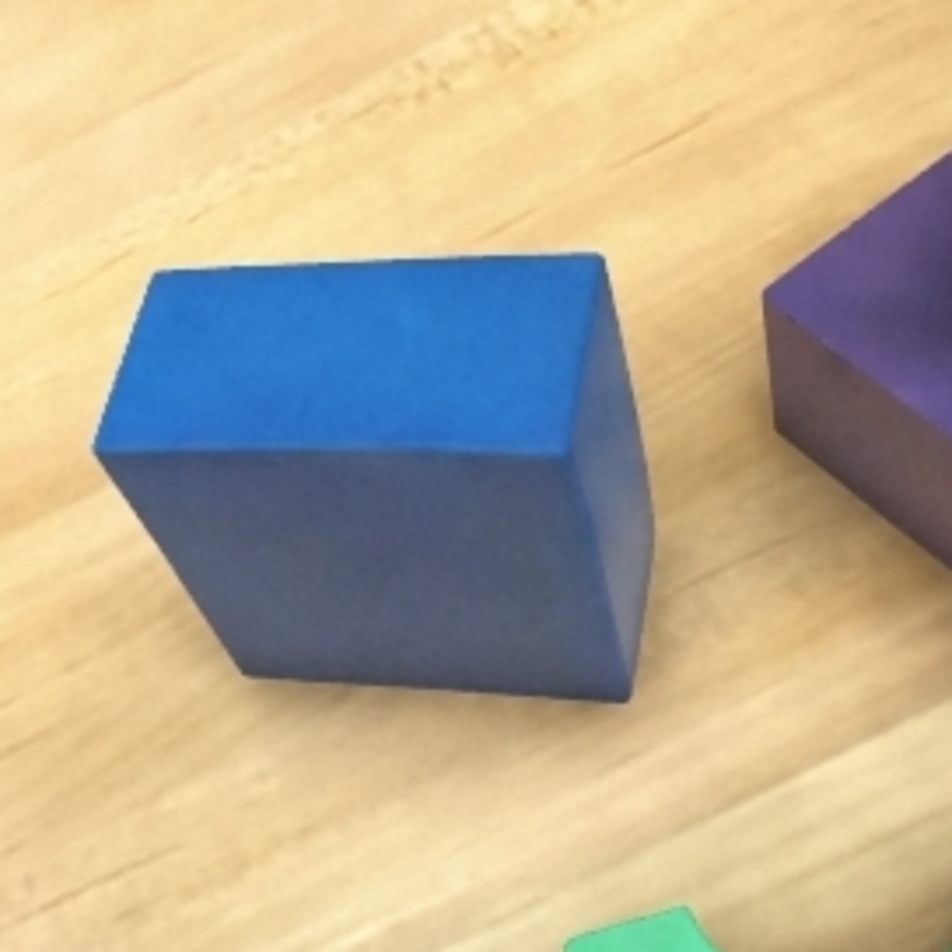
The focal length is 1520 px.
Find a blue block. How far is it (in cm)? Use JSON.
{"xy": [337, 449], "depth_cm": 22.0}
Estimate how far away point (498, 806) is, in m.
0.266
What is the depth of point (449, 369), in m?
0.220
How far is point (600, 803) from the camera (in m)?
0.261
